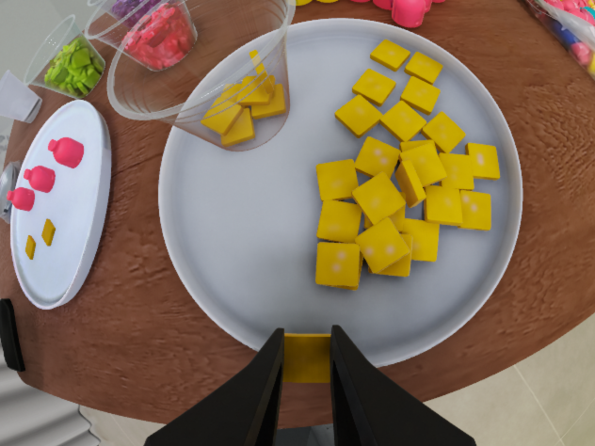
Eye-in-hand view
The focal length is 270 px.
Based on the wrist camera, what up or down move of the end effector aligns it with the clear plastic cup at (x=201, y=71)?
up by 13 cm
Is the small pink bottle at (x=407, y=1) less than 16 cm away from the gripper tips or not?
no
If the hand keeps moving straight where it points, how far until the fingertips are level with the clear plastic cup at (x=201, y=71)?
10 cm
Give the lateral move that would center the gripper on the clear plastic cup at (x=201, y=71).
left by 7 cm
